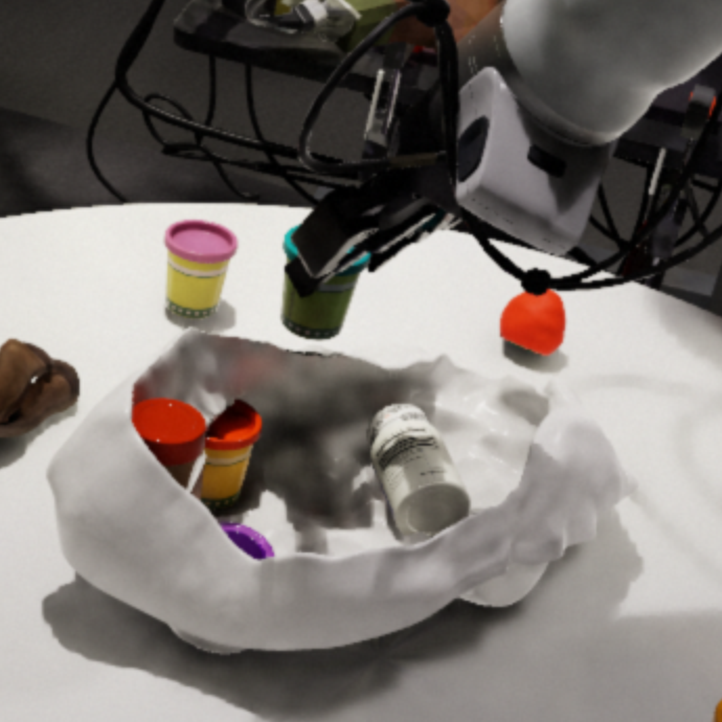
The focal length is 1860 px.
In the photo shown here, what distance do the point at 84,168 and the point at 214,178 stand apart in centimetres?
20.5

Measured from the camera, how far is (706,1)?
0.816 m

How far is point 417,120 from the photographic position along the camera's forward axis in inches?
37.44

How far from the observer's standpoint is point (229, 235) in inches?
50.33

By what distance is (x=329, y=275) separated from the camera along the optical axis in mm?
1029

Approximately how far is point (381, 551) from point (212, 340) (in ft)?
0.607

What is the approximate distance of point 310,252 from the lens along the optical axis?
3.247ft

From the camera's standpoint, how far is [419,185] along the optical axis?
955 millimetres

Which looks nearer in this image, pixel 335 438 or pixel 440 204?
pixel 440 204

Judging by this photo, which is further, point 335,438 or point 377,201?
point 335,438

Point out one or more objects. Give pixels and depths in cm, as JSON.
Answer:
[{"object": "white bag", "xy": [346, 574], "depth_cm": 95.1}, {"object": "play dough tub", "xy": [193, 291], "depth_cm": 126.8}]

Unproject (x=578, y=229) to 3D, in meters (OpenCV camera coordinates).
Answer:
(0.104, -0.063, 0.892)

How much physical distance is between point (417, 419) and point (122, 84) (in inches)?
35.03

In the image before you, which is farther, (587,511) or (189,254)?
(189,254)

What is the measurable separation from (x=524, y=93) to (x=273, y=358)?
0.283 metres

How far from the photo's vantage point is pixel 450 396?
3.946ft

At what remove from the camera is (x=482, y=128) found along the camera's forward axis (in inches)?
34.78

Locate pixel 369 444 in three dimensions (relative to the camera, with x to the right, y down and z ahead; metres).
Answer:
(0.005, 0.052, 1.165)
